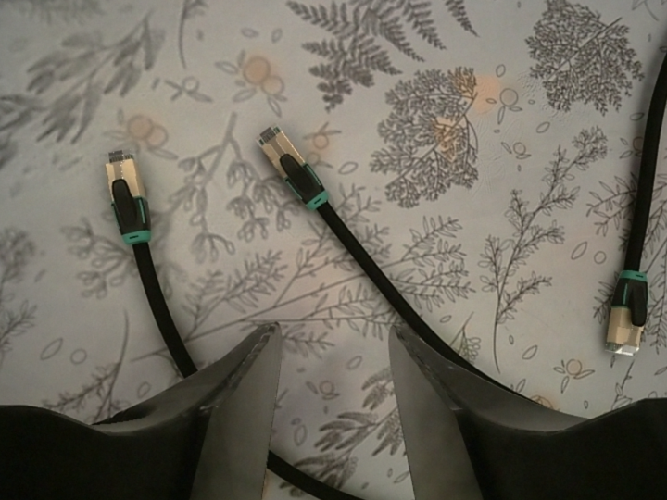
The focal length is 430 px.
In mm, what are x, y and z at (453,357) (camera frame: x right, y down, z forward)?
(54, 49, 190)

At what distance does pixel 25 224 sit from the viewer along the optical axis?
0.602 ft

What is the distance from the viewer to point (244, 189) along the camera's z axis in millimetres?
193

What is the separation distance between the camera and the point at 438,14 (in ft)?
0.677

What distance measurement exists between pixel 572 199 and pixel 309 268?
134 millimetres

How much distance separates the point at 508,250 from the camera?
0.666 ft

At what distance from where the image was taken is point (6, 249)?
0.598 feet

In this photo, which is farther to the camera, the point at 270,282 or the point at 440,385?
the point at 270,282

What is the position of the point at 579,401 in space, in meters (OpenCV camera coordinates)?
(0.119, 0.073, 0.202)

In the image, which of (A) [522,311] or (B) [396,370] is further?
(A) [522,311]

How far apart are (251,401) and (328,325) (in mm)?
91

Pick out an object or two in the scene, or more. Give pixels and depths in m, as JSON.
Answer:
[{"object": "black cable plug", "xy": [130, 194], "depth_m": 0.175}]

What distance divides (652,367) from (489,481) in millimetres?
193

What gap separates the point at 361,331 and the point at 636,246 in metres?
0.139

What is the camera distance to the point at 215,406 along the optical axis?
0.252 ft

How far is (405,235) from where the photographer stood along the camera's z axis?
199mm

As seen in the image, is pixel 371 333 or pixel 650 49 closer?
pixel 371 333

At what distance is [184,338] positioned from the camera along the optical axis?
0.613 ft
